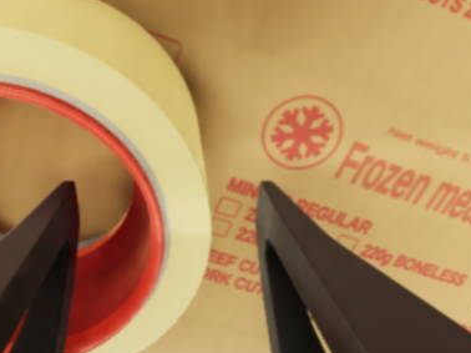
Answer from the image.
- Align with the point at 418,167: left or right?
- right
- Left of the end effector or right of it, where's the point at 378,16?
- right
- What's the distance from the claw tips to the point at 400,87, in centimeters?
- roughly 8.0 cm
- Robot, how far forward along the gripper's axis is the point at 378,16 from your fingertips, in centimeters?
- roughly 4.0 cm
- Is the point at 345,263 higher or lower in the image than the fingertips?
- lower
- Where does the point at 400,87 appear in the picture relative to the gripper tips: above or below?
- above
